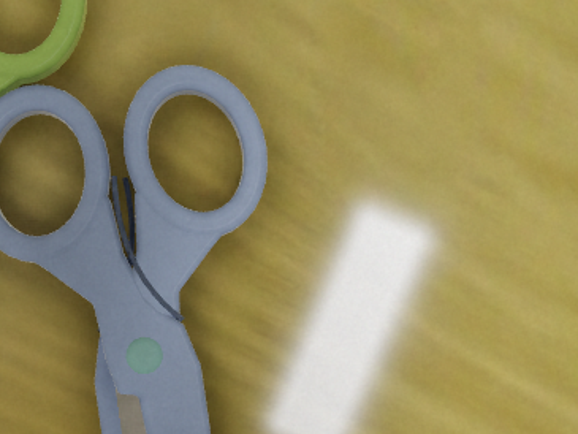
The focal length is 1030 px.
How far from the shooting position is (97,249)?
214 mm

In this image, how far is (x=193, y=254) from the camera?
216 mm

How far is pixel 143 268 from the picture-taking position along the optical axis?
0.21m

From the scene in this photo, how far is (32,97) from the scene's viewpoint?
0.703 ft

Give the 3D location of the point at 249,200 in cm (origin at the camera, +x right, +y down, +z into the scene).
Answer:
(-0.8, -0.4, 21.8)

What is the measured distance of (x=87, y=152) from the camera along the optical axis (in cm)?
21.5

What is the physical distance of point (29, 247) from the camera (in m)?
0.21

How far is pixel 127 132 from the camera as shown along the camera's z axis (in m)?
0.22

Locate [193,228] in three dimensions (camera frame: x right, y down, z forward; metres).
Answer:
(-0.020, 0.002, 0.216)

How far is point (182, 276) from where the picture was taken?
21.5 centimetres

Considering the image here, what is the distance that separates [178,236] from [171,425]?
0.128ft

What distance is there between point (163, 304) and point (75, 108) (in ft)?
0.15

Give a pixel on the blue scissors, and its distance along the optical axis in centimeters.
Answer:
(146, 341), 21.3 centimeters
